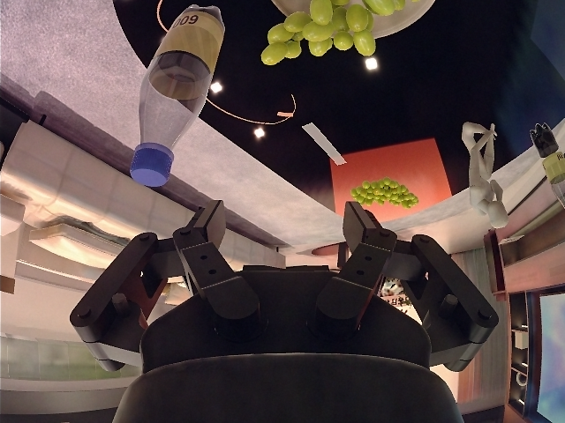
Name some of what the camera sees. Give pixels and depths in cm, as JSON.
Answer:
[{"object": "seated figurine", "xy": [497, 218], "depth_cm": 36.8}, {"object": "leather furniture", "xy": [65, 240], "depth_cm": 101.4}]

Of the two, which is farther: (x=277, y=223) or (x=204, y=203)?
(x=277, y=223)

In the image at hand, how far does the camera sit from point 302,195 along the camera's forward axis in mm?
1644

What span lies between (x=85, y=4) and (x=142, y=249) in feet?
2.748

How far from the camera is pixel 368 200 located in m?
0.711

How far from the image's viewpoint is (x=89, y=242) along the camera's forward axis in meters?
1.150

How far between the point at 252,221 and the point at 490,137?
1834 mm

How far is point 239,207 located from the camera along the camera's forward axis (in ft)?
5.977

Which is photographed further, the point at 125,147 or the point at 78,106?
the point at 125,147

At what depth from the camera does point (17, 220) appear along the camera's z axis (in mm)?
692

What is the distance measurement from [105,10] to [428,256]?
2.892 feet

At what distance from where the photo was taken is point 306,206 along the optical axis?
5.976 feet

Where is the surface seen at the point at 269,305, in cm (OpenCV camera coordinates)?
(-0.4, 2.8, 7.3)

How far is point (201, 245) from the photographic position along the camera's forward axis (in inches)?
3.59

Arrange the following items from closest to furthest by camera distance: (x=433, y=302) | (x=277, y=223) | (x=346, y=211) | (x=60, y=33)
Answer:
(x=433, y=302)
(x=346, y=211)
(x=60, y=33)
(x=277, y=223)

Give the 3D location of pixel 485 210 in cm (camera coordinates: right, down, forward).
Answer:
(39.1, -0.3, 39.5)

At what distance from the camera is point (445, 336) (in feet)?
0.211

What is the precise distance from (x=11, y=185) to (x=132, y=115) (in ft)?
2.108
